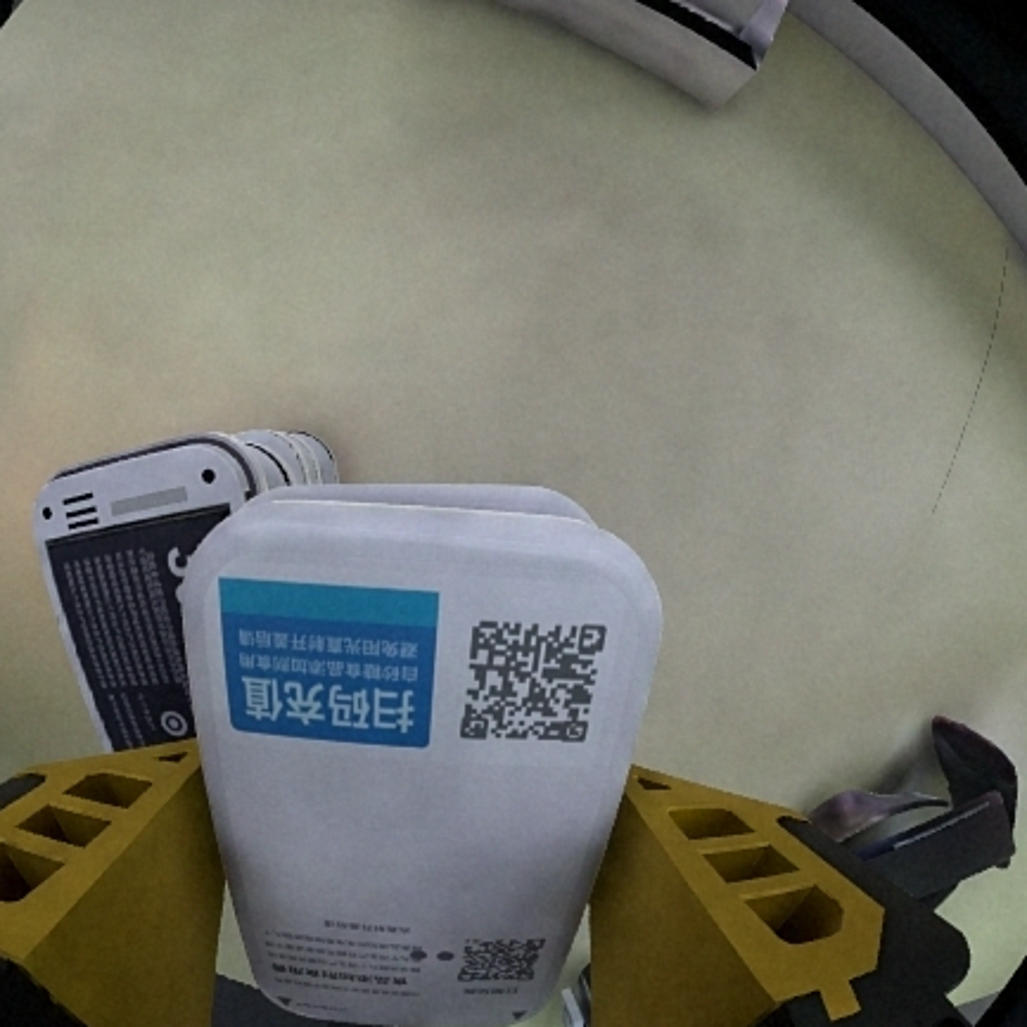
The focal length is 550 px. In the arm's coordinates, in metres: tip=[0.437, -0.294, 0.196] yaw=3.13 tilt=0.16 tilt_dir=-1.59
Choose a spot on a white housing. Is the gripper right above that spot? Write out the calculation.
White housing: at (655, 24)
Going straight down, the gripper lands at: (425, 594)
Gap right in the picture ≈ 0.060 m
Gap up in the picture ≈ 0.204 m
Picture right, in the arm's axes = (cos(yaw), sin(yaw)) = (cos(3.13), sin(3.13)) = (-1.000, 0.012)
Picture up, in the arm's axes = (-sin(yaw), cos(yaw)) = (-0.012, -1.000)
Move = gap right × picture right + gap up × picture up = 0.060 × (-1.000, 0.012) + 0.204 × (-0.012, -1.000) = (-0.062, -0.203) m
New position = tip + move = (0.437, -0.294) + (-0.062, -0.203) = (0.375, -0.497) m
Distance to move = √((-0.062)² + (-0.203)²) = 0.212 m
Lined up (within 0.02 m)? 0.212 ≥ 0.02, so no
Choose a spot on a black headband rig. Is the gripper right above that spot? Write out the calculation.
Black headband rig: at (850, 812)
Going straight down, the gripper lands at: (425, 594)
Gap right in the picture ≈ 0.199 m
Gap up in the picture ≈ -0.086 m
Picture right, in the arm's axes = (cos(yaw), sin(yaw)) = (cos(3.13), sin(3.13)) = (-1.000, 0.012)
Picture up, in the arm's axes = (-sin(yaw), cos(yaw)) = (-0.012, -1.000)
Move = gap right × picture right + gap up × picture up = 0.199 × (-1.000, 0.012) + (-0.086) × (-0.012, -1.000) = (-0.198, 0.088) m
New position = tip + move = (0.437, -0.294) + (-0.198, 0.088) = (0.239, -0.206) m
Distance to move = √((-0.198)² + 0.088²) = 0.217 m
Lined up (within 0.02 m)? 0.217 ≥ 0.02, so no
